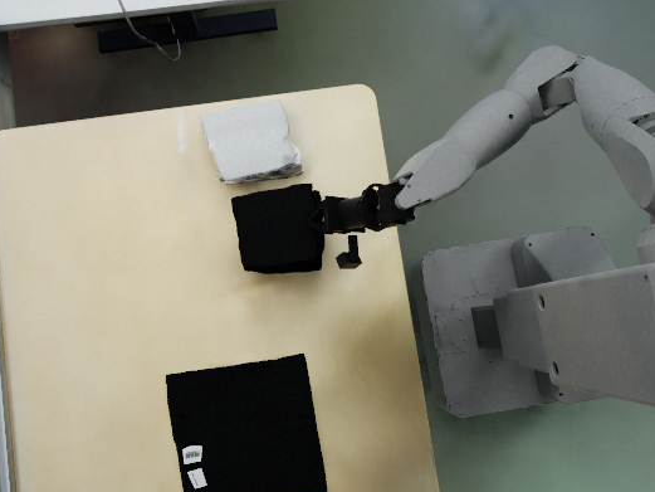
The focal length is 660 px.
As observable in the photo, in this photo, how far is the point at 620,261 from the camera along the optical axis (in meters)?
2.272

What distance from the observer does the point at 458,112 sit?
7.598 feet

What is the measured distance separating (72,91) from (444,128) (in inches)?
51.57

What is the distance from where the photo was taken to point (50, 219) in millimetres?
1476

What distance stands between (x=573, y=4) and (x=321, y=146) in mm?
1388

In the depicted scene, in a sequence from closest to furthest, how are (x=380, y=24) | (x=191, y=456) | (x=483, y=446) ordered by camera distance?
(x=191, y=456)
(x=483, y=446)
(x=380, y=24)

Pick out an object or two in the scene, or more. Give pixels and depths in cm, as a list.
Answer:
- folded white towel (239,155): 142.5 cm
- folded black towel (288,233): 132.5 cm

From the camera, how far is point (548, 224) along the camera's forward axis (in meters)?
2.278

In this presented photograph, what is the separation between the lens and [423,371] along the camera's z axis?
7.216 ft

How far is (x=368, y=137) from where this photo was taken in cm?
152.8

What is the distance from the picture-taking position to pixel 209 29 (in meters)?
2.288

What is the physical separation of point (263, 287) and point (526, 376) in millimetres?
927

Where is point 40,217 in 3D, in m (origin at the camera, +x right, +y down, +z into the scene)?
(-0.656, -0.066, 1.475)

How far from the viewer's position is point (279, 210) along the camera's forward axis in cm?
132.5

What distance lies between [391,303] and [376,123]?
41.7 centimetres

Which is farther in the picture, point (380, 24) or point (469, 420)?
point (380, 24)

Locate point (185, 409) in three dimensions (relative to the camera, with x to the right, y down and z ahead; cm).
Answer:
(-31.4, 36.1, 143.5)

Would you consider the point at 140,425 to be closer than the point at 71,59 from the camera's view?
Yes
